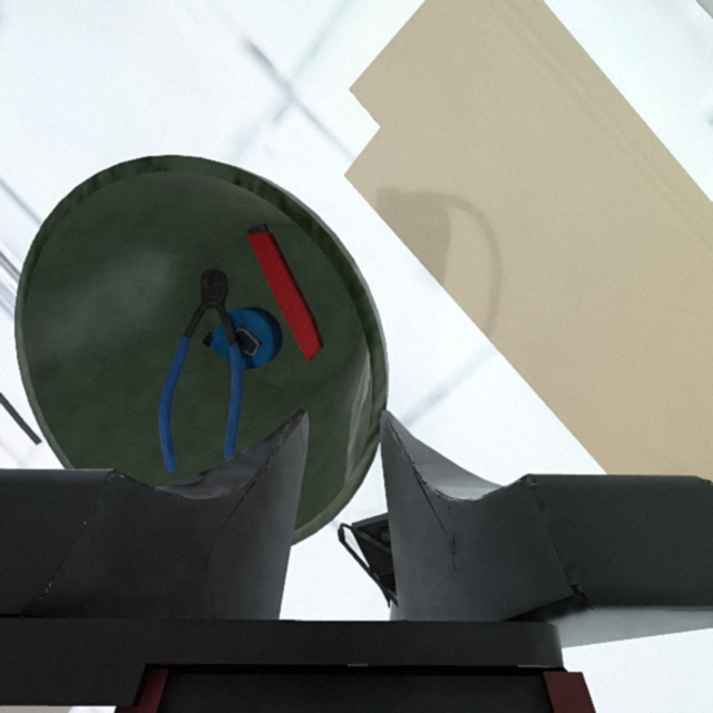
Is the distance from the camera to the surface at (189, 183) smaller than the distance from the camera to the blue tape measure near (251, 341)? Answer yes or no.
yes
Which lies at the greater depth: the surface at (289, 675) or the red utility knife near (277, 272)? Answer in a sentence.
The red utility knife near (277, 272) is further away.
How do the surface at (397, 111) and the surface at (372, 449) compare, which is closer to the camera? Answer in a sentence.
That would be the surface at (372, 449).
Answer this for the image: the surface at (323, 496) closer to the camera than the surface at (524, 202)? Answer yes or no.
yes
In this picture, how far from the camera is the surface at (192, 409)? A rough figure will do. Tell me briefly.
Estimated at 32 cm.
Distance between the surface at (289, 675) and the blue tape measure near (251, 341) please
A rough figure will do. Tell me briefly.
About 34 cm.
